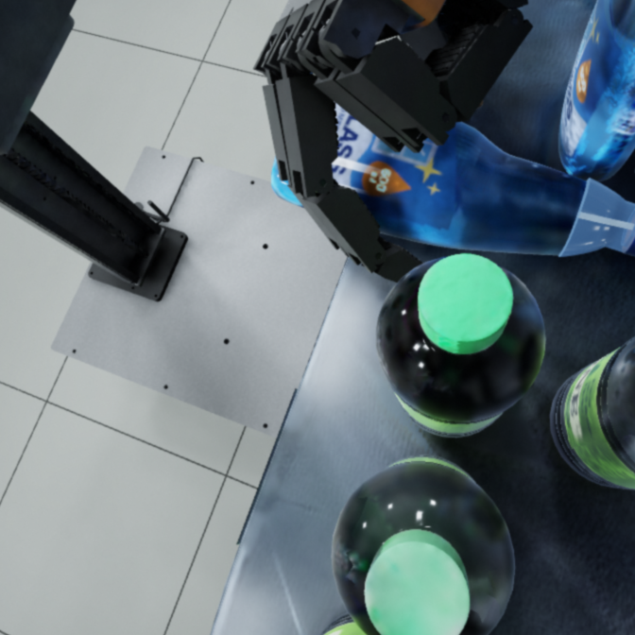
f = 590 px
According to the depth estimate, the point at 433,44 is 14.7in from the camera.
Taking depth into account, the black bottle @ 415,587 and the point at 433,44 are 12.9in apart.
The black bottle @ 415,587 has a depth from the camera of 6.8in.
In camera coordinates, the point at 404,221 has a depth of 14.3in.
